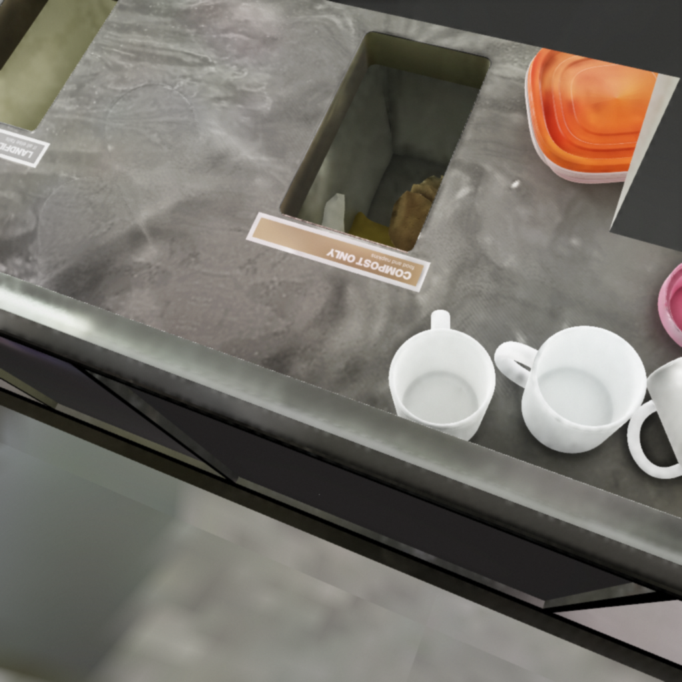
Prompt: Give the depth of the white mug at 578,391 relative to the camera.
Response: 609 millimetres.

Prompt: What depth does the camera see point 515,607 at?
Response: 1350 millimetres.

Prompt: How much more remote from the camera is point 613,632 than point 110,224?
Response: 487 millimetres.

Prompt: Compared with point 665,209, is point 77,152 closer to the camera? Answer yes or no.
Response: No.

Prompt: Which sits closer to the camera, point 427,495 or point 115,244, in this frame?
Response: Point 427,495.

